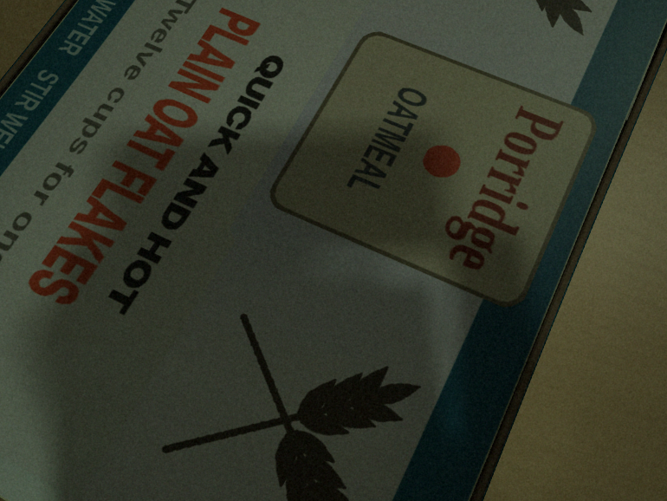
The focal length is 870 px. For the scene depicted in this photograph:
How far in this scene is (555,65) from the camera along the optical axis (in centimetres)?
29.6

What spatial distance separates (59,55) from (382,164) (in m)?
0.117

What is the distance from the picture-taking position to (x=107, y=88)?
0.953ft

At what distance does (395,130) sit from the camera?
285 millimetres

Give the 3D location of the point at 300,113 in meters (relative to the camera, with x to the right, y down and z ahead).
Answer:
(-0.011, -0.046, 0.288)

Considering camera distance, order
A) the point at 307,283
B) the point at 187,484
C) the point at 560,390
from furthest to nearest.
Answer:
the point at 560,390
the point at 307,283
the point at 187,484

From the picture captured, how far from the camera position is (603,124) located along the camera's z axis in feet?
0.938

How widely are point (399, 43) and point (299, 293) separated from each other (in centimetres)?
10.0

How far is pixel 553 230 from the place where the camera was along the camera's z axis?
0.882 ft

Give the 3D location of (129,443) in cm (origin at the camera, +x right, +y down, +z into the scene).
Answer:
(-5.6, 5.3, 23.7)

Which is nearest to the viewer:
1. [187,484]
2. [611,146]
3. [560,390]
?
[187,484]

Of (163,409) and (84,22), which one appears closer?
(163,409)

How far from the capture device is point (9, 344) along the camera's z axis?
0.249 meters

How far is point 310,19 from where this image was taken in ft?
1.000

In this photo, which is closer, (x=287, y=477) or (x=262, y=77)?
(x=287, y=477)

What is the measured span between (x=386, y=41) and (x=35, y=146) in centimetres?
12.3

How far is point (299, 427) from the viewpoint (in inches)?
9.44

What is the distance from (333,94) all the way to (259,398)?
0.107 m

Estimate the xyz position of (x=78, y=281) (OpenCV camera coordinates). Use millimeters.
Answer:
(-76, 9, 258)

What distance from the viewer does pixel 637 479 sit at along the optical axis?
0.420 meters

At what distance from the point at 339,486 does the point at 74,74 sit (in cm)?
16.3

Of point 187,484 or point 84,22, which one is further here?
point 84,22

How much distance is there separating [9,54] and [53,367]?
1.137 ft
